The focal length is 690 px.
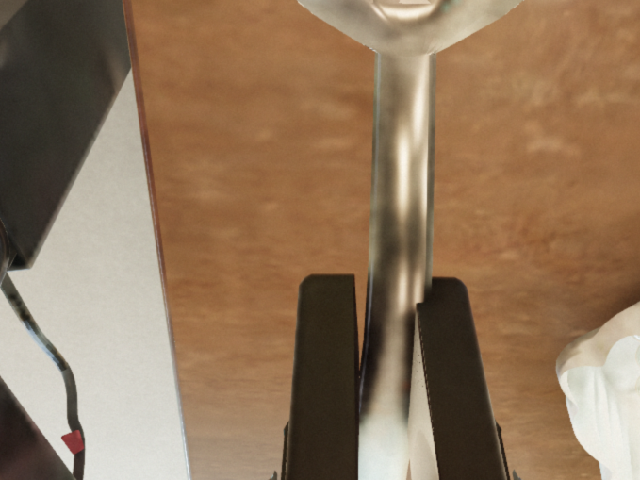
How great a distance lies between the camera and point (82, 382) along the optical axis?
1.49m

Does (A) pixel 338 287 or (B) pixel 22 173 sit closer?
(A) pixel 338 287

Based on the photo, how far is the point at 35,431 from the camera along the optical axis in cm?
39.0

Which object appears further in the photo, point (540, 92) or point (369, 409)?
point (540, 92)

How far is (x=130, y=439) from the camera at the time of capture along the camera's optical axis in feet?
5.32

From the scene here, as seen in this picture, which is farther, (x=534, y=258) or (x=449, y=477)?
(x=534, y=258)

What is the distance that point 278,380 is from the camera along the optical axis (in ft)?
0.90

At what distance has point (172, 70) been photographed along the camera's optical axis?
189 millimetres

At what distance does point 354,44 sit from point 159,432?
5.073 feet

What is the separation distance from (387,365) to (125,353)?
141.6cm

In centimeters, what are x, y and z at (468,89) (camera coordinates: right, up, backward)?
(4.1, 4.1, -19.0)

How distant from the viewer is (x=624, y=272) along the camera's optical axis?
0.760 feet

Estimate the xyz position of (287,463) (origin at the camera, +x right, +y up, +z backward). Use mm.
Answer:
(-3, -21, -65)

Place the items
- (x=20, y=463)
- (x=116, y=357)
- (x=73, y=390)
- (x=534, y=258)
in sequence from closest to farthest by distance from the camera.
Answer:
(x=534, y=258) < (x=20, y=463) < (x=73, y=390) < (x=116, y=357)

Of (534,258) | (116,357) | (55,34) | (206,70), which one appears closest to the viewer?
(206,70)

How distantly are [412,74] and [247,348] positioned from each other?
0.20m

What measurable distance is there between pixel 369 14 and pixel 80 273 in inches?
51.00

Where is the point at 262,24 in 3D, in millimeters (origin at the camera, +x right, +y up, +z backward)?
(-15, 55, -180)

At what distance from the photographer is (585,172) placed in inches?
8.11

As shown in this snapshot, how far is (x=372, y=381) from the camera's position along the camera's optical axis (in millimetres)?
85

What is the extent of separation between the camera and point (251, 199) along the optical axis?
0.710ft

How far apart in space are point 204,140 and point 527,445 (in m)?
0.20

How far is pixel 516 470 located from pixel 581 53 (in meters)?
0.20
